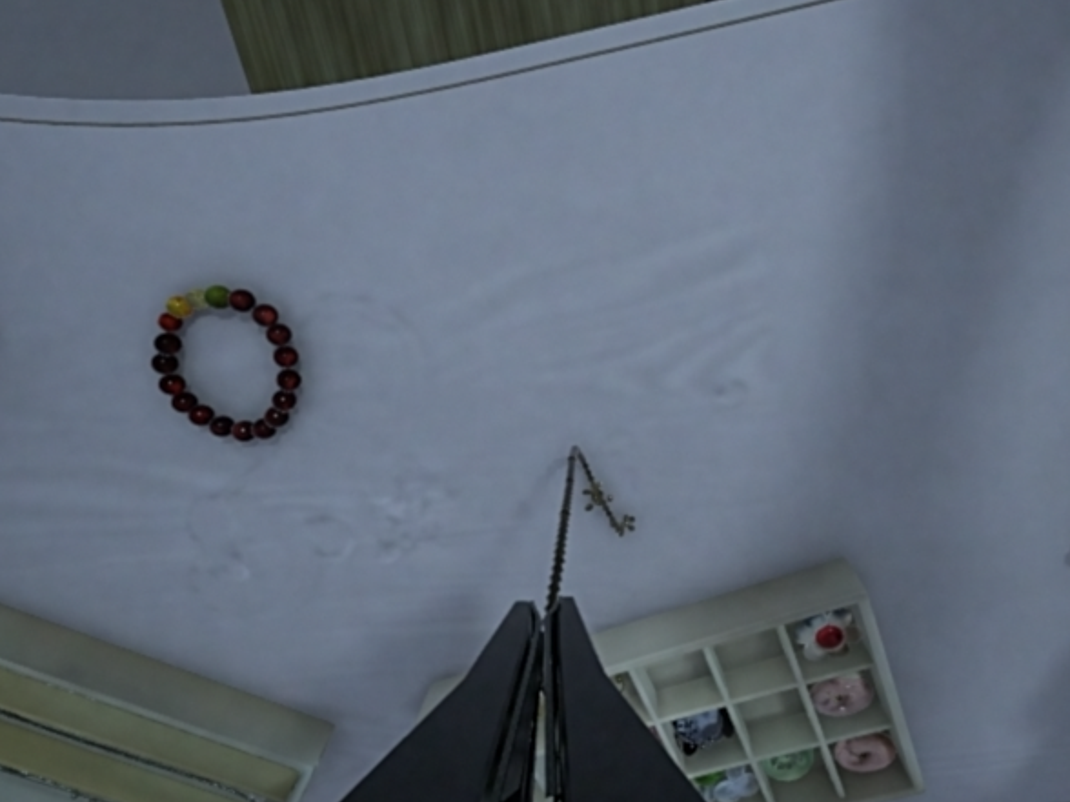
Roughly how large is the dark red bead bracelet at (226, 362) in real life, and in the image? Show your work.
Real span: about 6.0 cm
Edge pixels: (158, 352), (300, 374)
Span in the image = sqrt((300 - 158)^2 + (374 - 352)^2) = 144 px
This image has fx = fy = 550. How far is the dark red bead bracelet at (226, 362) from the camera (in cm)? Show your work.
Depth = focal length * real span / span in the image = 550 * 6.0 / 144 = 22.9 cm
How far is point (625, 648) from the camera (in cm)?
27.3
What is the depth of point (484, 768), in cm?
6.7
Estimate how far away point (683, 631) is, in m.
0.27
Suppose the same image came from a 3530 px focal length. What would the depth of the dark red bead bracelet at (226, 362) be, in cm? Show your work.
Depth = focal length * real span / span in the image = 3530 * 6.0 / 144 = 147.1 cm
